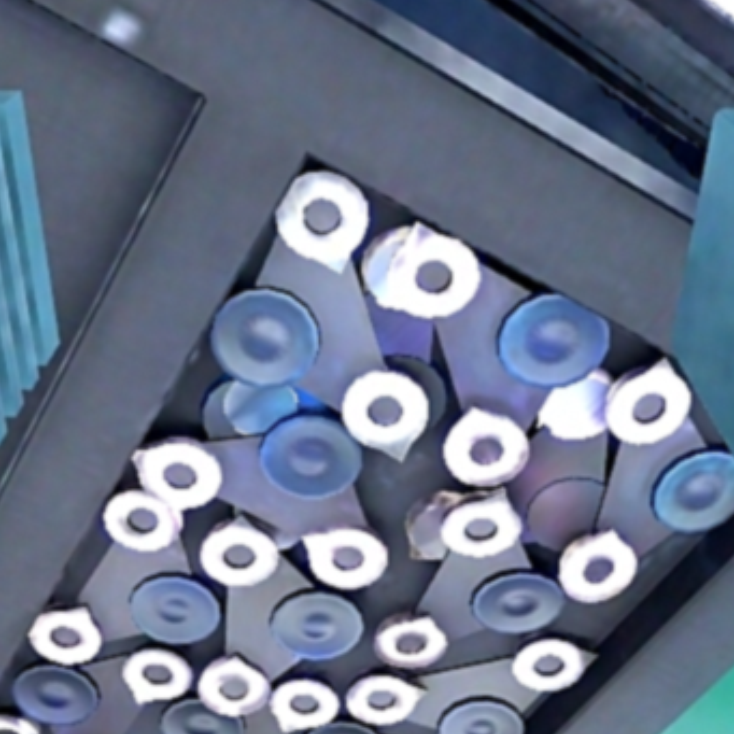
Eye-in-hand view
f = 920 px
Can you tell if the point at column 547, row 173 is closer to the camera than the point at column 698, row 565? Yes.
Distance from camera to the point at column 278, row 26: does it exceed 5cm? Yes.
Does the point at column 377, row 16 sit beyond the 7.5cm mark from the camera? Yes.
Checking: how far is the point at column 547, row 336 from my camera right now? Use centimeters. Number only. 14.5
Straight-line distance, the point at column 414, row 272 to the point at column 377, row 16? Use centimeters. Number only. 3.8
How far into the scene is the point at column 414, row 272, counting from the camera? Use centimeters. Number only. 13.8
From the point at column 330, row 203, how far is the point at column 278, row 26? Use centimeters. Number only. 2.8
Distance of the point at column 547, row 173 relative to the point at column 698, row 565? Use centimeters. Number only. 8.4
